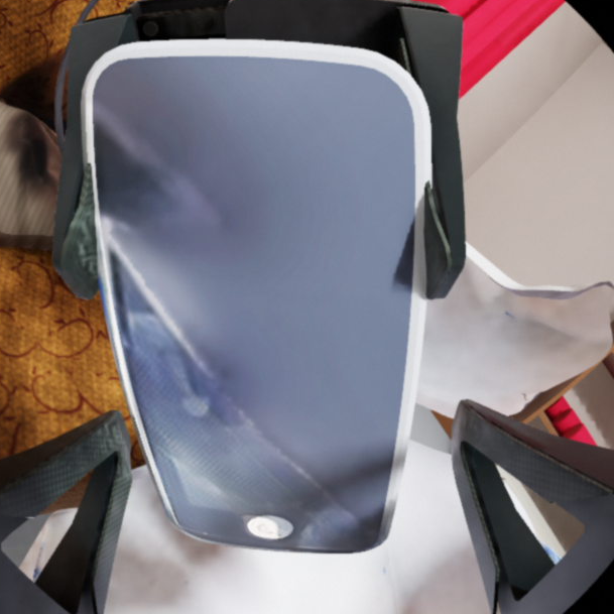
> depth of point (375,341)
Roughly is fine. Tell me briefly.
Roughly 8 centimeters.
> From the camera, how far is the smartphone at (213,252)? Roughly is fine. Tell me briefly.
Looks like 7 centimeters.
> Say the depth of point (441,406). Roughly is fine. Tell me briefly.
I'd say 44 centimeters.
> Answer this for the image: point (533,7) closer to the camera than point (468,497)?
No
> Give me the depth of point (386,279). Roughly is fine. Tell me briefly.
I'd estimate 8 centimeters.
